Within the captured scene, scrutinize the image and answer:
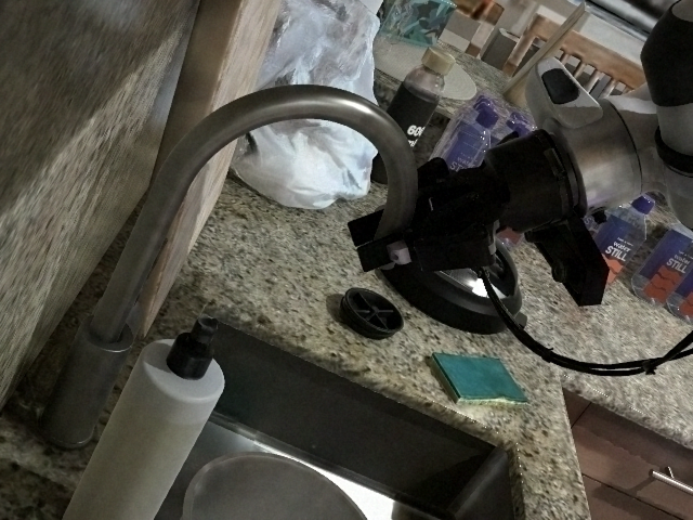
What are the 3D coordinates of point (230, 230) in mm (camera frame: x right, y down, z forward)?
(-148, -38, 1184)

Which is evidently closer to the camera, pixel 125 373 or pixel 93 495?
pixel 93 495

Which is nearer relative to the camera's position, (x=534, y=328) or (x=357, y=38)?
(x=357, y=38)

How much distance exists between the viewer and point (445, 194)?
76.8cm

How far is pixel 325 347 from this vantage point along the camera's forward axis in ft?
3.506

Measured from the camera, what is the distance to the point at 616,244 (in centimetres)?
151.9

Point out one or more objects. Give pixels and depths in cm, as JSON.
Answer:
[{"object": "green sponge", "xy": [479, 382], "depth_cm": 113.6}, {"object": "faucet", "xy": [69, 410], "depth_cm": 75.0}, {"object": "black sink stopper", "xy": [374, 324], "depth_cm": 113.8}, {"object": "white bottle", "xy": [156, 445], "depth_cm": 62.9}]

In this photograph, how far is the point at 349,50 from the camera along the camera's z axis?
1263 millimetres

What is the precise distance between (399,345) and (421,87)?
482mm

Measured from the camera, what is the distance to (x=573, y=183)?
0.738m

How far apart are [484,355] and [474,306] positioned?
67mm

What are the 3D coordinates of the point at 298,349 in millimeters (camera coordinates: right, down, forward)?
(-55, 102, 1058)

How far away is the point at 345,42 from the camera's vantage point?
126.8 centimetres

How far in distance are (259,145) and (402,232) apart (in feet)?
1.844

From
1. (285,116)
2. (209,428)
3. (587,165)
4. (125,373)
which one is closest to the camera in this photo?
(285,116)

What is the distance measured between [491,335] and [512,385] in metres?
0.126

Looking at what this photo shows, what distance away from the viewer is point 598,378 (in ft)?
4.363

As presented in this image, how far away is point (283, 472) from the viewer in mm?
907
